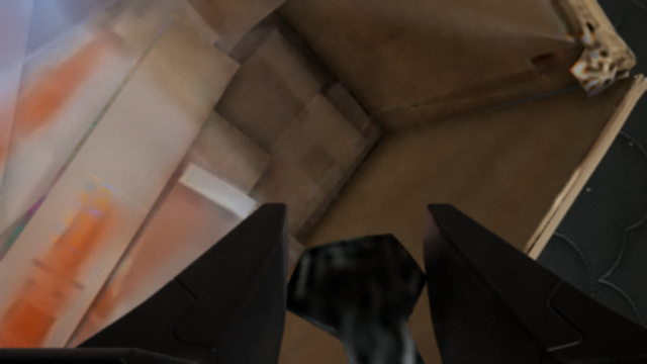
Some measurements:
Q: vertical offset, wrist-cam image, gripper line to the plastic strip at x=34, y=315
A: down: 5.6 inches
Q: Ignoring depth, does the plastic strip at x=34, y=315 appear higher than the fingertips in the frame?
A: no
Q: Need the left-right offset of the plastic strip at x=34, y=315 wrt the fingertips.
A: left: 5.6 inches
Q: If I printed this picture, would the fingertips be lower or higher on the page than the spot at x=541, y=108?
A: lower
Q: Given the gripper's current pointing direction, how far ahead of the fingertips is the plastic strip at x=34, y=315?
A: about 6.3 inches
